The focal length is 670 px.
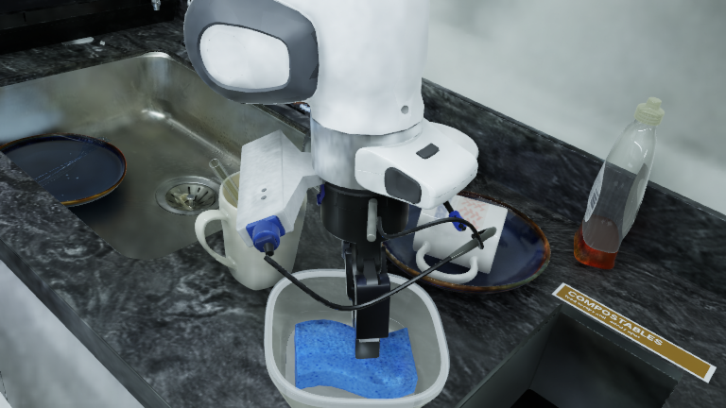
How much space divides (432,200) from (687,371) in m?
0.442

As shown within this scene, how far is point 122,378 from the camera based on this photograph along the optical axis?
0.661 m

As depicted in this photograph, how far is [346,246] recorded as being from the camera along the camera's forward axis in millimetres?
603

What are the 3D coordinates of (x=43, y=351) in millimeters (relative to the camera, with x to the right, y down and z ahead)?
(-394, 183, 831)

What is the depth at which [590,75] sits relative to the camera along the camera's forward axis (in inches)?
34.68

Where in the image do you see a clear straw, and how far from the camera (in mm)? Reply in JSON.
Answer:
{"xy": [226, 177], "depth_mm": 634}

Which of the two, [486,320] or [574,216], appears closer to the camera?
[486,320]

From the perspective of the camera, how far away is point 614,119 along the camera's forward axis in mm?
880

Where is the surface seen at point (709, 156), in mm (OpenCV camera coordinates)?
(421, -58, 818)

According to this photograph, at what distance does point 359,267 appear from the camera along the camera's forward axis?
55.0cm

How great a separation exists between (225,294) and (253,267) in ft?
0.157

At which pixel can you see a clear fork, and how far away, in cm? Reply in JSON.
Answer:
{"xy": [89, 148], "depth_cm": 115.3}

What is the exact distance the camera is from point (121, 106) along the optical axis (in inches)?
50.37

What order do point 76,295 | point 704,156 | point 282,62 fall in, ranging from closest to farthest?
point 282,62 → point 76,295 → point 704,156

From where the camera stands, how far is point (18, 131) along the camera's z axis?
3.759 ft

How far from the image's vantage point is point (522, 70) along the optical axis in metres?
0.943

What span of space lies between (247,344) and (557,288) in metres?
0.386

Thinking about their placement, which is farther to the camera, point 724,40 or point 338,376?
point 724,40

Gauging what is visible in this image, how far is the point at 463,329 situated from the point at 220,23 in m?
0.440

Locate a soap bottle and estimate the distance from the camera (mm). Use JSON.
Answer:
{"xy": [603, 238], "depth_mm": 834}
